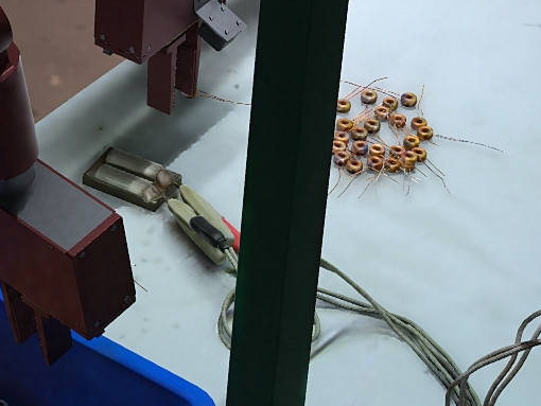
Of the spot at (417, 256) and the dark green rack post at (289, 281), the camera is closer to the dark green rack post at (289, 281).
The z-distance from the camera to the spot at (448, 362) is 2.14 m.
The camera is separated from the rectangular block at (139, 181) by 2.25 m.
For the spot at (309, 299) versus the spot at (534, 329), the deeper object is the spot at (534, 329).
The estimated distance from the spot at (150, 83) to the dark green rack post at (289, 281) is 0.48 m.
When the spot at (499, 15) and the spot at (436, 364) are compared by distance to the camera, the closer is the spot at (436, 364).
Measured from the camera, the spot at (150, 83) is 2.28 m away.
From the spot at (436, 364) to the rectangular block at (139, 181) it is 0.29 m.
